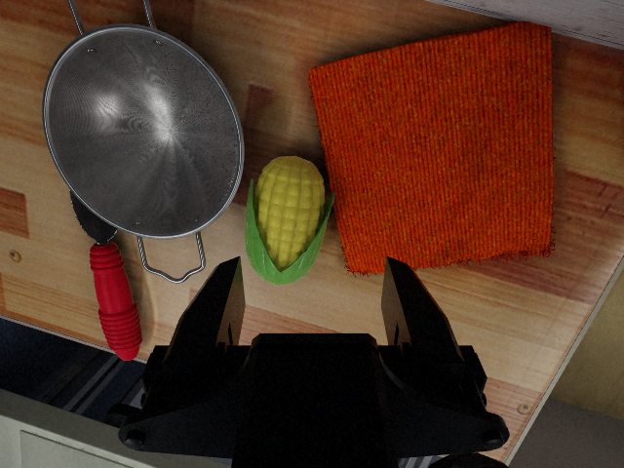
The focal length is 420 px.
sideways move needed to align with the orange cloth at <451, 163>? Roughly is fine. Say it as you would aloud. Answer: Seven centimetres to the right
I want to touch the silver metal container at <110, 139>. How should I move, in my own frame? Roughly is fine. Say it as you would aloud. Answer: Eleven centimetres to the left, then three centimetres up, then nine centimetres forward
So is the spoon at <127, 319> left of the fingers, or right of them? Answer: Left
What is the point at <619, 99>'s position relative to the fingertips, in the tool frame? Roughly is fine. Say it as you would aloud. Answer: Fourteen centimetres to the right, then six centimetres up, then six centimetres forward
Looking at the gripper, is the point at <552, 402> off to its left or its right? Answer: Right
